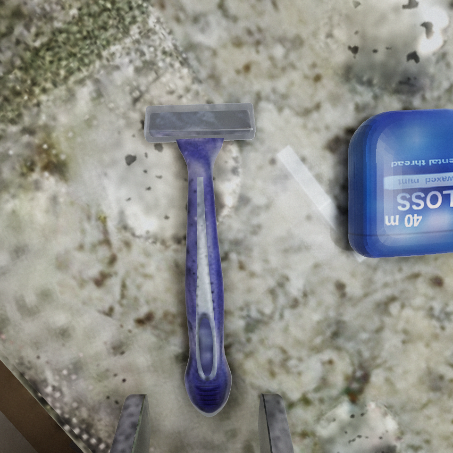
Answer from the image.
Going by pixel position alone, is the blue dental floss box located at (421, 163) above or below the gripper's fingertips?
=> Above.
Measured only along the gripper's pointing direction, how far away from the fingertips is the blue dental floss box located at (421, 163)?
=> 1.3 in.
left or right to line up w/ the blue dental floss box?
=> Right.
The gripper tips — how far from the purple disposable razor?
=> 2.1 in.
